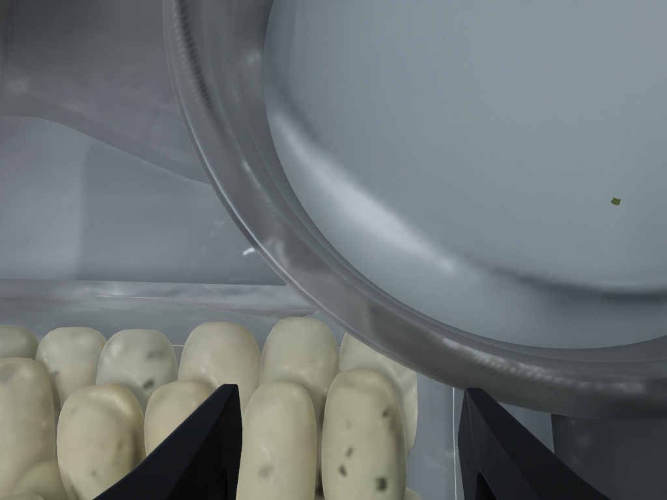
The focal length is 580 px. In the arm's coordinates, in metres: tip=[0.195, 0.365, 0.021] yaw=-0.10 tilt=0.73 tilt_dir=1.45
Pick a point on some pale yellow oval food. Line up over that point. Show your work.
Pale yellow oval food: pixel (355, 424)
Spot straight below the gripper: (341, 398)
Gap right in the picture ≈ 0.005 m
Gap up in the picture ≈ -0.010 m
Picture right, in the arm's axes = (cos(yaw), sin(yaw)) = (cos(-0.10), sin(-0.10)) = (0.995, -0.100)
Picture up, in the arm's axes = (-sin(yaw), cos(yaw)) = (0.100, 0.995)
Move = gap right · picture right + gap up · picture up = 0.005 · (0.995, -0.100) + (-0.010) · (0.100, 0.995) = (0.004, -0.010) m
Target = tip + move = (0.195, 0.365) + (0.004, -0.010) = (0.199, 0.355) m
Distance to move = √(0.004² + (-0.010)²) = 0.011 m
Lined up to begin with (within 0.02 m)? 0.011 < 0.02, so yes
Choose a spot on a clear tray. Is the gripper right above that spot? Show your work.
Clear tray: pixel (254, 296)
Spot straight below the gripper: (341, 398)
Gap right in the picture ≈ -0.037 m
Gap up in the picture ≈ 0.040 m
Picture right, in the arm's axes = (cos(yaw), sin(yaw)) = (cos(-0.10), sin(-0.10)) = (0.995, -0.100)
Picture up, in the arm's axes = (-sin(yaw), cos(yaw)) = (0.100, 0.995)
Move = gap right · picture right + gap up · picture up = -0.037 · (0.995, -0.100) + 0.040 · (0.100, 0.995) = (-0.033, 0.044) m
Target = tip + move = (0.195, 0.365) + (-0.033, 0.044) = (0.162, 0.409) m
Distance to move = √((-0.033)² + 0.044²) = 0.055 m
Lined up (within 0.02 m)? 0.055 ≥ 0.02, so no
